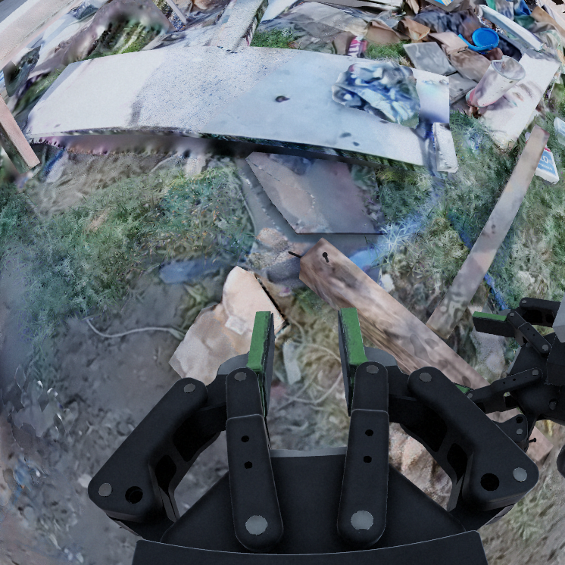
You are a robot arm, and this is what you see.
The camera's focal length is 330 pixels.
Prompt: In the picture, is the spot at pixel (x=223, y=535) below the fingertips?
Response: yes

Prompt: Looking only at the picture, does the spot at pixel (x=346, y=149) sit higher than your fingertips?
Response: yes

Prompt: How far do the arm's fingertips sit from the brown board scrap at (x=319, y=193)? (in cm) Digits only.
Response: 31.5

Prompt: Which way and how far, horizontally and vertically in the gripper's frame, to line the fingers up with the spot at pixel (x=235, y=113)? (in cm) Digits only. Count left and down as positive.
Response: [+9.8, -9.6]

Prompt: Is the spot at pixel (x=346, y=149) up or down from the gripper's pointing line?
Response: up

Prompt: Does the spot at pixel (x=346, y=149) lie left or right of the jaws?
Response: right

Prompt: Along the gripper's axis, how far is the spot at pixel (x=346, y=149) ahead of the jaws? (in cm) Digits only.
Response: 31.2

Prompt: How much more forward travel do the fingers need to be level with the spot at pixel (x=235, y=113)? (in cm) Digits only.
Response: 37.6

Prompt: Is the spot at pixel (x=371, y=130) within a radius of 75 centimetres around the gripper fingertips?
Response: yes

